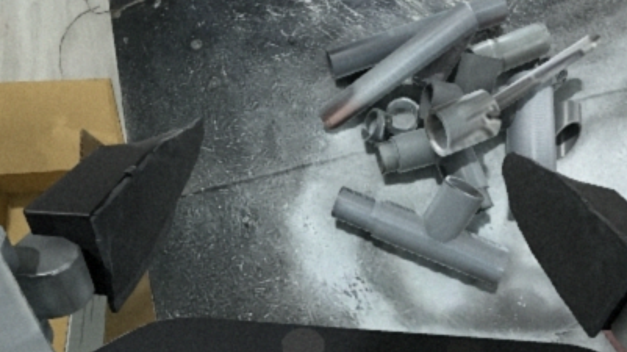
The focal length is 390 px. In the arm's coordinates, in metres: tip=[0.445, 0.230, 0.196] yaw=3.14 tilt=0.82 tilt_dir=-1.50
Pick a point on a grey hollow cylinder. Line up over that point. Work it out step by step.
Grey hollow cylinder: at (469, 127)
Going straight down, the gripper lands at: (347, 228)
Offset right in the image ≈ 0.072 m
Offset up in the image ≈ 0.056 m
Image right, in the arm's axes = (cos(yaw), sin(yaw)) = (cos(3.14), sin(3.14)) = (-1.000, 0.002)
Image up, in the arm's axes = (-sin(yaw), cos(yaw)) = (-0.002, -1.000)
Move = offset right × image right + offset up × image up = 0.072 × (-1.000, 0.002) + 0.056 × (-0.002, -1.000) = (-0.072, -0.056) m
Target = tip + move = (0.445, 0.230) + (-0.072, -0.056) = (0.373, 0.174) m
Distance to move = √((-0.072)² + (-0.056)²) = 0.091 m
Lined up to begin with (within 0.02 m)? 0.091 ≥ 0.02, so no
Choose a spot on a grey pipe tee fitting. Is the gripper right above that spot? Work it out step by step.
Grey pipe tee fitting: at (485, 265)
Going straight down, the gripper lands at: (347, 228)
Offset right in the image ≈ 0.090 m
Offset up in the image ≈ -0.024 m
Image right, in the arm's axes = (cos(yaw), sin(yaw)) = (cos(3.14), sin(3.14)) = (-1.000, 0.002)
Image up, in the arm's axes = (-sin(yaw), cos(yaw)) = (-0.002, -1.000)
Move = offset right × image right + offset up × image up = 0.090 × (-1.000, 0.002) + (-0.024) × (-0.002, -1.000) = (-0.090, 0.024) m
Target = tip + move = (0.445, 0.230) + (-0.090, 0.024) = (0.355, 0.254) m
Distance to move = √((-0.090)² + 0.024²) = 0.093 m
Lined up (within 0.02 m)? 0.093 ≥ 0.02, so no
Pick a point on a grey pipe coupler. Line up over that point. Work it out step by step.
Grey pipe coupler: at (538, 43)
Going straight down, the gripper lands at: (347, 228)
Offset right in the image ≈ 0.133 m
Offset up in the image ≈ 0.144 m
Image right, in the arm's axes = (cos(yaw), sin(yaw)) = (cos(3.14), sin(3.14)) = (-1.000, 0.002)
Image up, in the arm's axes = (-sin(yaw), cos(yaw)) = (-0.002, -1.000)
Move = offset right × image right + offset up × image up = 0.133 × (-1.000, 0.002) + 0.144 × (-0.002, -1.000) = (-0.133, -0.144) m
Target = tip + move = (0.445, 0.230) + (-0.133, -0.144) = (0.312, 0.086) m
Distance to move = √((-0.133)² + (-0.144)²) = 0.196 m
Lined up to begin with (within 0.02 m)? 0.196 ≥ 0.02, so no
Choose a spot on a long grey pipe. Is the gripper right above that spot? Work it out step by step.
Long grey pipe: at (426, 50)
Going straight down, the gripper lands at: (347, 228)
Offset right in the image ≈ 0.046 m
Offset up in the image ≈ 0.117 m
Image right, in the arm's axes = (cos(yaw), sin(yaw)) = (cos(3.14), sin(3.14)) = (-1.000, 0.002)
Image up, in the arm's axes = (-sin(yaw), cos(yaw)) = (-0.002, -1.000)
Move = offset right × image right + offset up × image up = 0.046 × (-1.000, 0.002) + 0.117 × (-0.002, -1.000) = (-0.046, -0.117) m
Target = tip + move = (0.445, 0.230) + (-0.046, -0.117) = (0.399, 0.113) m
Distance to move = √((-0.046)² + (-0.117)²) = 0.126 m
Lined up (within 0.02 m)? 0.126 ≥ 0.02, so no
